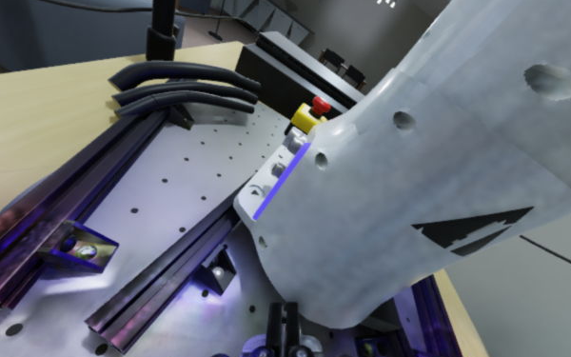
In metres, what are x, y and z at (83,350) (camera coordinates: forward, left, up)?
(0.102, 0.109, -0.093)

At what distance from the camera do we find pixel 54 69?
22.2 centimetres

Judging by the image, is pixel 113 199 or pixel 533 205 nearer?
pixel 533 205

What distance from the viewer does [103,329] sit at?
0.323 feet

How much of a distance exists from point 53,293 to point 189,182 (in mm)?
117

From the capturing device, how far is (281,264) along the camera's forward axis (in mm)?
132

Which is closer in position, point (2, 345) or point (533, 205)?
point (533, 205)

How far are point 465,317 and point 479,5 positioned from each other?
1.437ft

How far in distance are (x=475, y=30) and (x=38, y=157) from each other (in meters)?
0.287

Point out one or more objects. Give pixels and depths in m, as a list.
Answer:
- rectangular box (313, 75): 0.476 m

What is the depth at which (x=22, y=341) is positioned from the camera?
9.5 centimetres

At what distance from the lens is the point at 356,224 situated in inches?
3.93

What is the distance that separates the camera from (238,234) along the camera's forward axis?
19.2 centimetres

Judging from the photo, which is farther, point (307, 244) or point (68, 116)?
point (68, 116)

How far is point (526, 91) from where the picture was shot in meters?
0.059

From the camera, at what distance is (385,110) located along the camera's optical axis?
3.63 inches

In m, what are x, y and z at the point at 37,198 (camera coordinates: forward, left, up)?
(0.115, 0.148, -0.012)

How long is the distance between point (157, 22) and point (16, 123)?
0.749 feet
